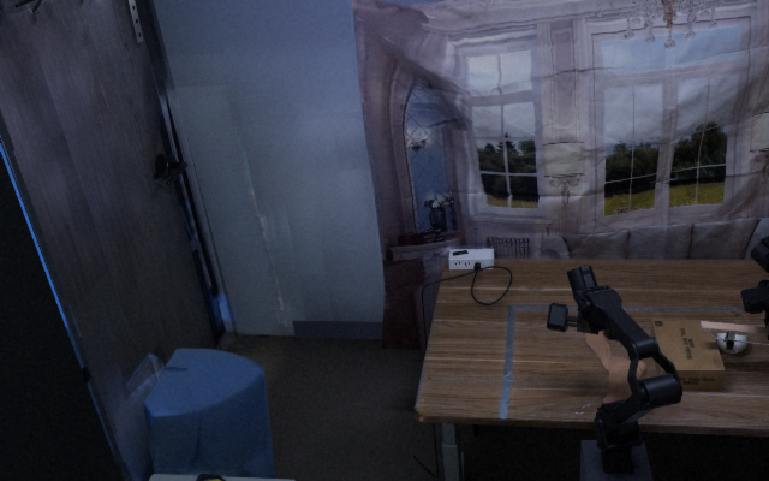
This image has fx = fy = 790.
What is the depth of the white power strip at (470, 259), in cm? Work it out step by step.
Physical size: about 14.4 cm
Opposite edges: (448, 259), (494, 259)
Apparent size = 494 - 448 = 46 px
Depth = focal length * physical size / apparent size = 790 * 14.4 / 46 = 247.3 cm
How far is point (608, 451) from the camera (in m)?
1.689
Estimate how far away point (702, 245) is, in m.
2.410
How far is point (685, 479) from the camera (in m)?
2.761
